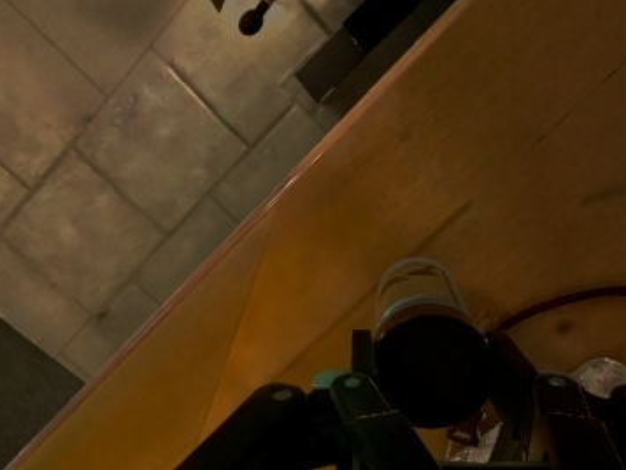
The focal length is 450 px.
Say how far point (162, 95) is from point (405, 27). (in metres) Digits only.
0.595
What depth would a depth sensor at the camera report for point (405, 27), in metres? Digits only.
1.090
Checking: how far is point (298, 421) from my camera right now, in metres? Digits only.
0.110
